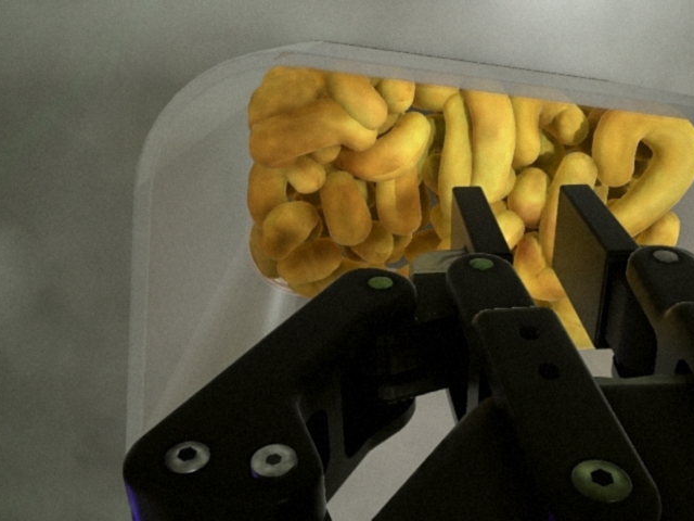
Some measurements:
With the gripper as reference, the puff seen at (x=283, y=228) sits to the left.
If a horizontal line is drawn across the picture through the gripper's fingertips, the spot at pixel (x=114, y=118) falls above it.
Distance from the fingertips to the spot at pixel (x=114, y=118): 16.2 centimetres.
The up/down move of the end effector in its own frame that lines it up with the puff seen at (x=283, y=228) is 2.5 centimetres down.
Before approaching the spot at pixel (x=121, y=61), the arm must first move 12.2 centimetres to the left and 1.7 centimetres up.
